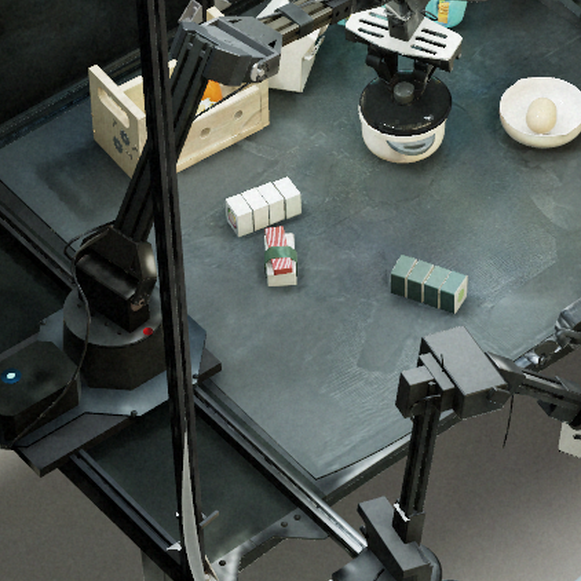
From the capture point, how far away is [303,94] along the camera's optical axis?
411.1cm

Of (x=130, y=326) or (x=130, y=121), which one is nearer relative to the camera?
(x=130, y=326)

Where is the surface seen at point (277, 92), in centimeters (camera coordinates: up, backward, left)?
(26.3, -411.5, 1.7)

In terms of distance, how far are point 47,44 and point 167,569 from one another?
812mm

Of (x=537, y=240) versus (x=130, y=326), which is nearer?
(x=130, y=326)

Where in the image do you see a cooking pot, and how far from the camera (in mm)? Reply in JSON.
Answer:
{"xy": [404, 145], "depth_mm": 3967}

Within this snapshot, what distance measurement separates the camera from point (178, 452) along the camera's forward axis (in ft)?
11.10

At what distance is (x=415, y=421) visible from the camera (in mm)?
3266

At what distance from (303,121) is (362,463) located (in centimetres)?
59.8

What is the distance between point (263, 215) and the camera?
3.92 metres

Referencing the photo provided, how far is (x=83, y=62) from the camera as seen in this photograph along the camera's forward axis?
4.11m

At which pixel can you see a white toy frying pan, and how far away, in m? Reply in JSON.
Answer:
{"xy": [567, 98], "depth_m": 4.071}

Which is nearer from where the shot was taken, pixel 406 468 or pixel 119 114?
pixel 406 468

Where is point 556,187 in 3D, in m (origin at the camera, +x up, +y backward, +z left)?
(0.132, -3.974, -0.341)

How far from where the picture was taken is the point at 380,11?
3.94 metres

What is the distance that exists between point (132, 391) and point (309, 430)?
21.7 cm

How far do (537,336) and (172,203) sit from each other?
2.685 ft

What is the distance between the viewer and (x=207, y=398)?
3713 millimetres

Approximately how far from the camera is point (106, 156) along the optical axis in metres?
4.04
